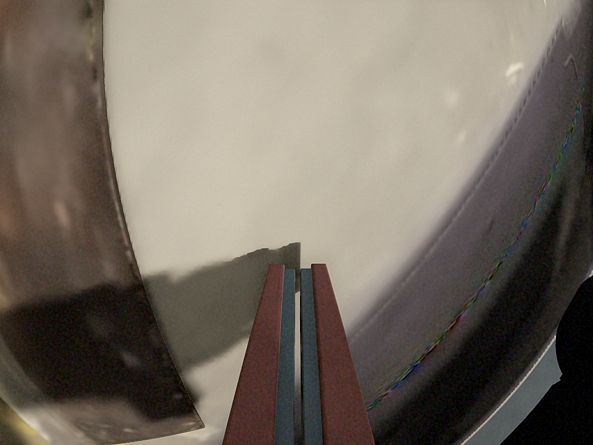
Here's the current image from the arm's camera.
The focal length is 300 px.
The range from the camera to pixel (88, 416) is 9 cm.
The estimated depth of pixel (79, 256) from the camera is 7 cm.
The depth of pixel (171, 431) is 11 cm.
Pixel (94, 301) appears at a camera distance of 7 cm.
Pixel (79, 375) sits 8 cm from the camera.
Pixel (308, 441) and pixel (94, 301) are 7 cm apart.
